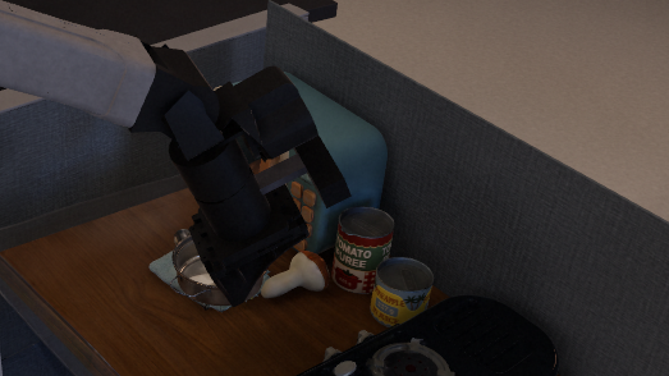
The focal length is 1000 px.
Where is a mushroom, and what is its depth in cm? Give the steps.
Pixel: (316, 269)
Edge pixels: (271, 276), (327, 268)
Span in pixels = √((327 - 271)² + (276 - 268)²) = 57 px
Real span ≈ 6.5 cm
Distance = focal length × real span / span in pixels = 1000 × 6.5 / 57 = 114.0 cm
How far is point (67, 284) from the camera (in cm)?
112.9
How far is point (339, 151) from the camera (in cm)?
115.2
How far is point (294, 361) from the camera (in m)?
1.068
